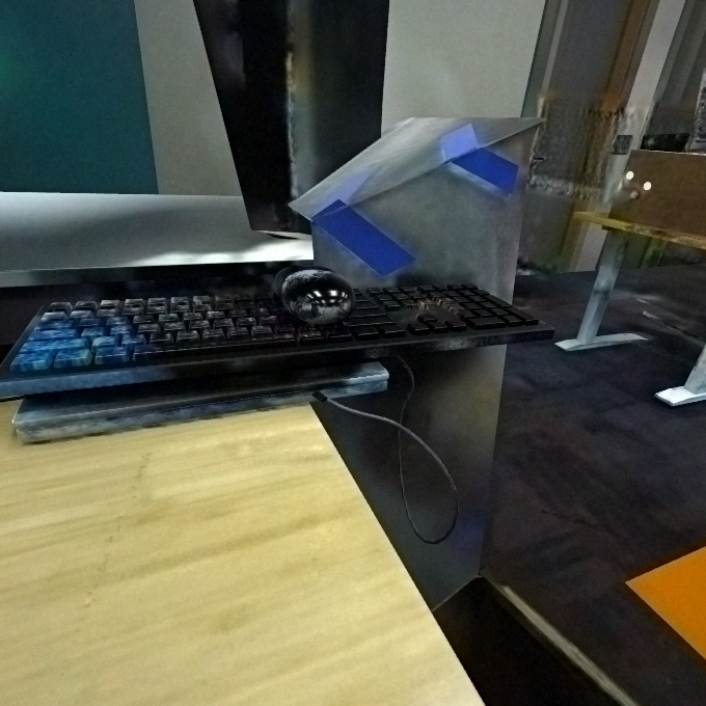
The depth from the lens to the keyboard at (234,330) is 33.8 cm.
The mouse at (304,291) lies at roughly 33.5 cm from the camera.
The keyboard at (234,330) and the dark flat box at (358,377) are 10.5 cm apart.
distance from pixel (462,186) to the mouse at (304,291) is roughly 44.3 cm
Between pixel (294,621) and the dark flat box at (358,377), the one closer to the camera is pixel (294,621).
